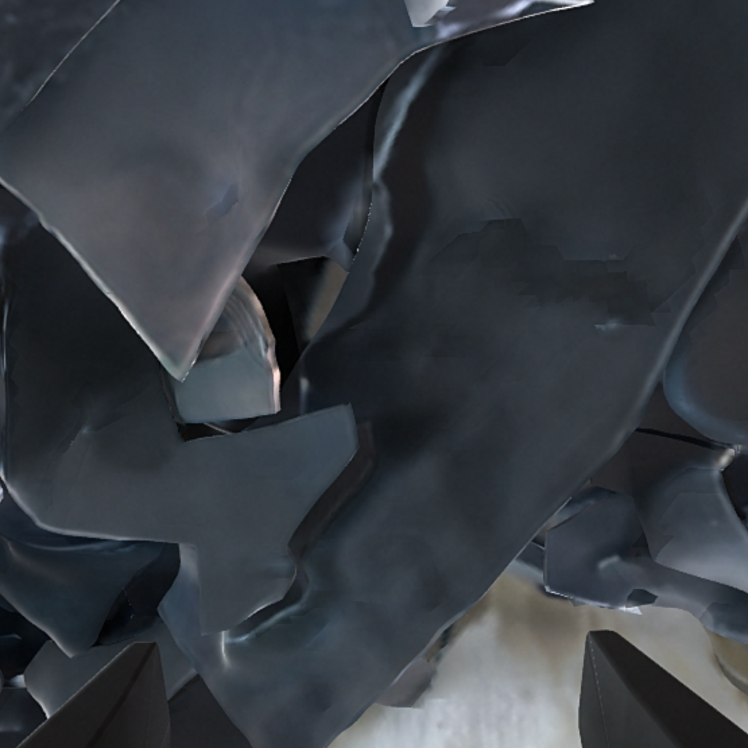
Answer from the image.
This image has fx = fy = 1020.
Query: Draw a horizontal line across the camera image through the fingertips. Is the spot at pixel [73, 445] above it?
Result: Yes.
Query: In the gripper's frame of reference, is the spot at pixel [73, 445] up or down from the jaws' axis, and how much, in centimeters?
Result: Down: 1.4 cm.
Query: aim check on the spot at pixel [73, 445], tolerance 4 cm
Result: No.
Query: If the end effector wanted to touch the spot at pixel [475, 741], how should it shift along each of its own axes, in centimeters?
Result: Right: 3.3 cm, down: 12.2 cm, forward: 10.9 cm.
